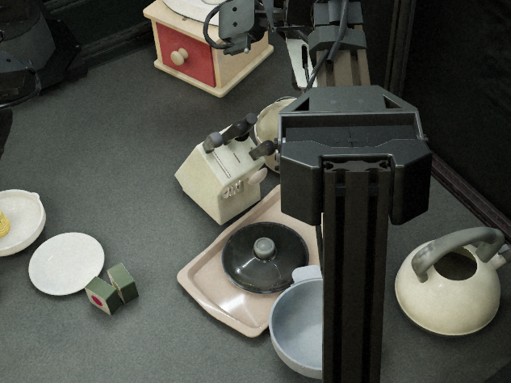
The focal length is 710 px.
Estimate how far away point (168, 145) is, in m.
1.094
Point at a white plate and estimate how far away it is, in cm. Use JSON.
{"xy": [82, 254], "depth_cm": 96.8}
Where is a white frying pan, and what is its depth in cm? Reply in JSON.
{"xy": [23, 225], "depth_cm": 100.7}
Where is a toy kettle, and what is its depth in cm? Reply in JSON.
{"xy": [449, 271], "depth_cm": 91.0}
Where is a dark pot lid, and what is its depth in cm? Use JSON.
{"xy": [261, 267], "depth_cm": 91.4}
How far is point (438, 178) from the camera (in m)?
1.006
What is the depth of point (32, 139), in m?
1.123
